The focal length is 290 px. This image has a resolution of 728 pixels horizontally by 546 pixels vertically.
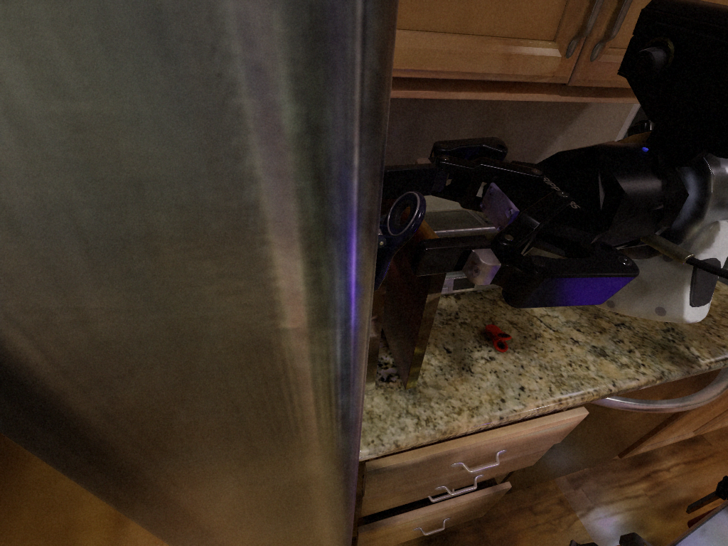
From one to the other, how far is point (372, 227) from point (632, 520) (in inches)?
70.64

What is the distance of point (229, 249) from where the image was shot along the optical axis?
0.230 ft

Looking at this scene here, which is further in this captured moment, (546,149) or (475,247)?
(546,149)

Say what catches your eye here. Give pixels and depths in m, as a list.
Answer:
- red clip (497,338): 0.685 m
- dark clamp (399,233): 0.167 m

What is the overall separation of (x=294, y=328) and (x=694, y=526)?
687mm

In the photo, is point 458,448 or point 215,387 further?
point 458,448

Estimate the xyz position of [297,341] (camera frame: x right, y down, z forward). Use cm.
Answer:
(-2.1, 2.2, 9.4)

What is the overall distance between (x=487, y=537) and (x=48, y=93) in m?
1.55

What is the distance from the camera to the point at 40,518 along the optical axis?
117mm

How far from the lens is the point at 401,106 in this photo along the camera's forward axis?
0.79 meters

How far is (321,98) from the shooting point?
0.06 m

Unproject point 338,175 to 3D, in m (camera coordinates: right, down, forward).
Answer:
(-0.006, -0.022, 0.066)

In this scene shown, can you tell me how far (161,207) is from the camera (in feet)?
0.20

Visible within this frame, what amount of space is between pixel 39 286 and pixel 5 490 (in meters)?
0.10

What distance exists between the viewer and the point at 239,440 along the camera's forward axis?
0.12 m

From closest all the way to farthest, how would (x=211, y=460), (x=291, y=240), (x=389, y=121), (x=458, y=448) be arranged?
(x=291, y=240) → (x=211, y=460) → (x=458, y=448) → (x=389, y=121)

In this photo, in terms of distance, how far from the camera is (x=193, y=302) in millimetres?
77

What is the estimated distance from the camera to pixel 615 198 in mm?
167
